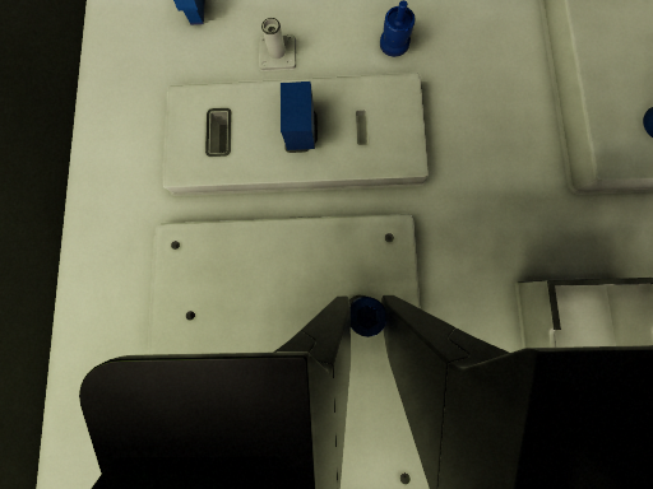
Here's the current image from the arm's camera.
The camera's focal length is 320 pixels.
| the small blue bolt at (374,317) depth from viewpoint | 4.2in |
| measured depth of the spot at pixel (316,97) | 5.6in |
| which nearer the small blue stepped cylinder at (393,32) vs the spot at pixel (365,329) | the spot at pixel (365,329) |
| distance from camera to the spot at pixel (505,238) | 5.4in |
